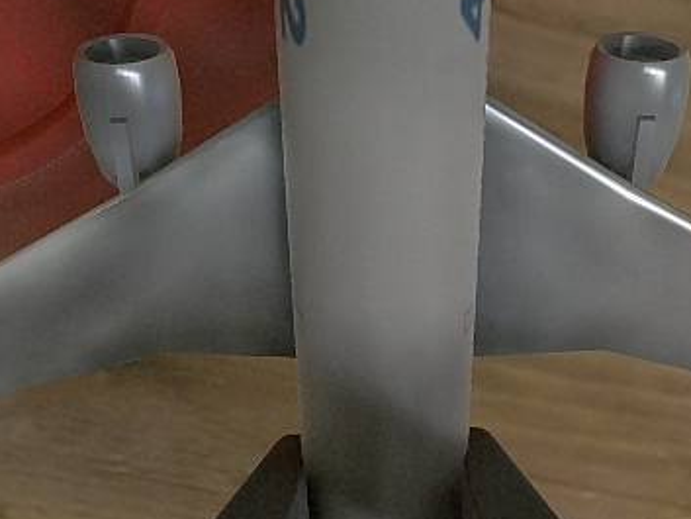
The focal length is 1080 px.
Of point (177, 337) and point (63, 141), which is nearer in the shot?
point (177, 337)

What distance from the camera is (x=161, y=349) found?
0.343ft

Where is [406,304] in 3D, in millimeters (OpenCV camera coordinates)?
(5, 4, 88)

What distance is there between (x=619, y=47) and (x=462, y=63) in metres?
0.023

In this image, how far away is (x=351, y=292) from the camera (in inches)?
3.47

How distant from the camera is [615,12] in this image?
0.178m

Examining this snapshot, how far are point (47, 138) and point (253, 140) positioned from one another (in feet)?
0.142

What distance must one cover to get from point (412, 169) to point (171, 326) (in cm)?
3.3

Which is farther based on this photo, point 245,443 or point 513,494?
point 245,443

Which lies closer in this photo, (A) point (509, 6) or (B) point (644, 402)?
(A) point (509, 6)

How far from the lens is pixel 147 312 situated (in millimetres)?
101

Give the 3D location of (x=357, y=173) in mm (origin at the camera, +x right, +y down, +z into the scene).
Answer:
(1, -7, 82)

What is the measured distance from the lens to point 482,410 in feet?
0.716

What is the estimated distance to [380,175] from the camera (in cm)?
8.2

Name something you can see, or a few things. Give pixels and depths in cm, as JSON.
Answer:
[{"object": "grey toy airplane", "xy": [382, 175], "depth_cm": 8.2}]

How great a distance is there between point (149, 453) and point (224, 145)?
0.145 m

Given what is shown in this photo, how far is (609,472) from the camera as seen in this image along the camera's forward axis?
22.6 cm

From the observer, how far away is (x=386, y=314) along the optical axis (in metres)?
0.089
